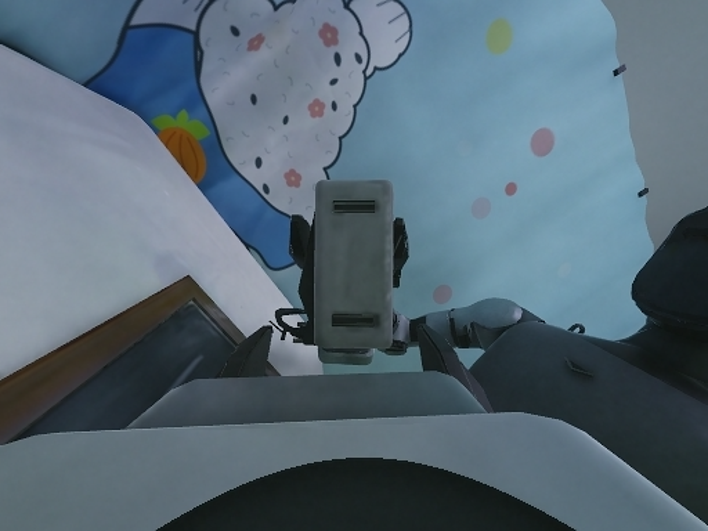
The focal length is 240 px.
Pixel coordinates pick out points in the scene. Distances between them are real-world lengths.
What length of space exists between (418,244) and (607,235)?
566 mm

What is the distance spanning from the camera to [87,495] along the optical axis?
0.01 metres

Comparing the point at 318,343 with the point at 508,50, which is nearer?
the point at 318,343

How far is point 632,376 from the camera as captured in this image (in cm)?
20.3

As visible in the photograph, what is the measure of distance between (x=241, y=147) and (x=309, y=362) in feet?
1.51

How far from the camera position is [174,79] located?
0.40 m

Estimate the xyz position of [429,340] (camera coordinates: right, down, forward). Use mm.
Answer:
(37, 37, 115)

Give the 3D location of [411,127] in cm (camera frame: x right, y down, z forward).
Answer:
(13.2, -31.7, 54.8)

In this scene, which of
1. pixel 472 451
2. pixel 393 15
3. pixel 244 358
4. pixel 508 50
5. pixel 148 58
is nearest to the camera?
pixel 472 451

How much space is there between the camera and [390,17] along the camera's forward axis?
471 millimetres

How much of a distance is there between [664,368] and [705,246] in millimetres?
126

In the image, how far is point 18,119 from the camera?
0.20 metres

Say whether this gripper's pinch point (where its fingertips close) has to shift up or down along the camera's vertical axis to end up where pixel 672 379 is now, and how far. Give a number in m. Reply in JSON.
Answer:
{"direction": "down", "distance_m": 0.061}

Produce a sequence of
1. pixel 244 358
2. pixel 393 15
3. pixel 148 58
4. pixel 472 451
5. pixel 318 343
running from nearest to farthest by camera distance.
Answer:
pixel 472 451 < pixel 244 358 < pixel 318 343 < pixel 148 58 < pixel 393 15

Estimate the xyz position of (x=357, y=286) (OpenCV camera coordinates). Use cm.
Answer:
(0.2, 1.3, 14.5)

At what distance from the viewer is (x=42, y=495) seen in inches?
0.48

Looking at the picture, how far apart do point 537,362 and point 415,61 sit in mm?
601

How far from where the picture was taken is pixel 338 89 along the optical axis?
0.49 metres

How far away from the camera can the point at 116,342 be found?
16.4 centimetres

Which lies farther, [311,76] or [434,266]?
[434,266]

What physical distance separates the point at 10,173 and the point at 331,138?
1.541ft

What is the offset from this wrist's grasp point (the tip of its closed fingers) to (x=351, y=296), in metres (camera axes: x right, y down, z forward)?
(0.003, -0.016, 0.010)

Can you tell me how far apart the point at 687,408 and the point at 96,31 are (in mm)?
666

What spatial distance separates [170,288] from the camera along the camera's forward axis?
0.24m

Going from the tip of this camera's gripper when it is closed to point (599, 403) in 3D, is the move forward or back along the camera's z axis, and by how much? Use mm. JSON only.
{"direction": "forward", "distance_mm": 61}

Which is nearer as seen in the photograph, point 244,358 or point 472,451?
point 472,451

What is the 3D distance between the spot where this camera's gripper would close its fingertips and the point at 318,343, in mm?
25
